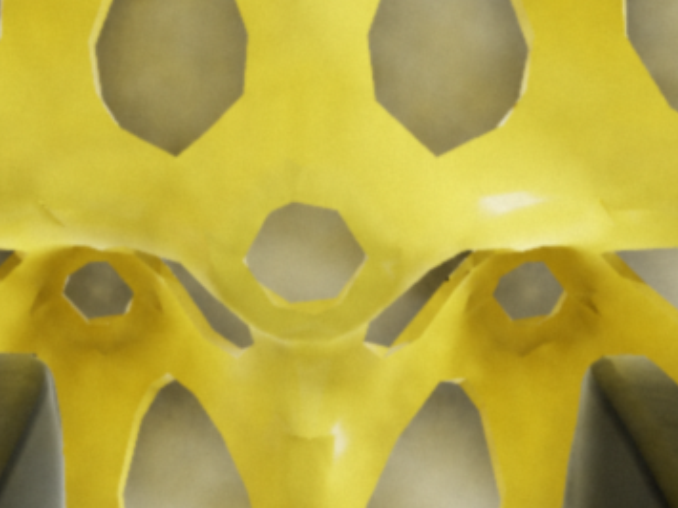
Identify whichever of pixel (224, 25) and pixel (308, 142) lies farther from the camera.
pixel (224, 25)
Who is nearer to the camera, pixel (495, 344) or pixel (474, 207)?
pixel (474, 207)
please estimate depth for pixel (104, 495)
approx. 14.8cm
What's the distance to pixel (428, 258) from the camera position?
approx. 11.6cm
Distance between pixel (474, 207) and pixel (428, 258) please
approx. 0.7cm
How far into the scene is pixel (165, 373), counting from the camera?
approx. 15.5cm
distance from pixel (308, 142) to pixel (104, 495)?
approx. 5.6cm
